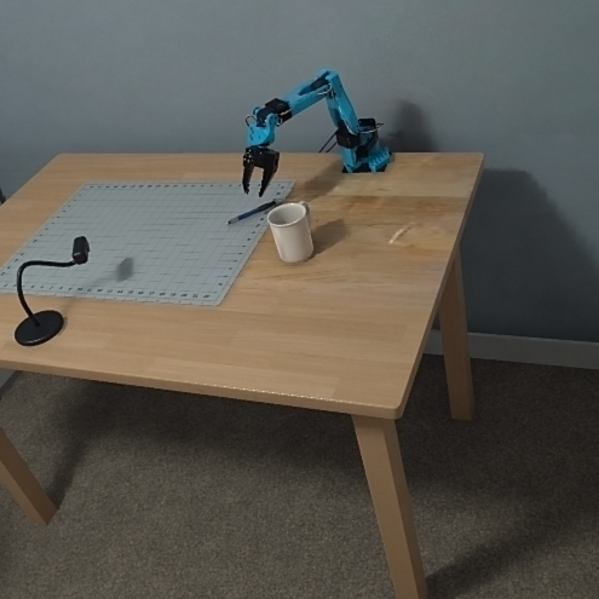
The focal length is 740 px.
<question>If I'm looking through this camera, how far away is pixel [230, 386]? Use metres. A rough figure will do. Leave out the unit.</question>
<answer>1.2</answer>
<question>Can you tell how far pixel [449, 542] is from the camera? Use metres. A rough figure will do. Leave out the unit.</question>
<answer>1.7</answer>
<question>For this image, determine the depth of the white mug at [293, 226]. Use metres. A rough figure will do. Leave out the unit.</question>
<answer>1.4</answer>
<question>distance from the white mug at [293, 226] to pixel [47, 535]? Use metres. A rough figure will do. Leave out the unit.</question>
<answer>1.2</answer>
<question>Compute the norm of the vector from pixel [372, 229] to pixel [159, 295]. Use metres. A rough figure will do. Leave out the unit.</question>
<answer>0.4</answer>
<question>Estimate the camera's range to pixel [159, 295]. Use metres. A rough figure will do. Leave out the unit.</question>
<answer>1.5</answer>
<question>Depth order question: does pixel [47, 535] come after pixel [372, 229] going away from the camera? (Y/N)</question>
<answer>Y</answer>
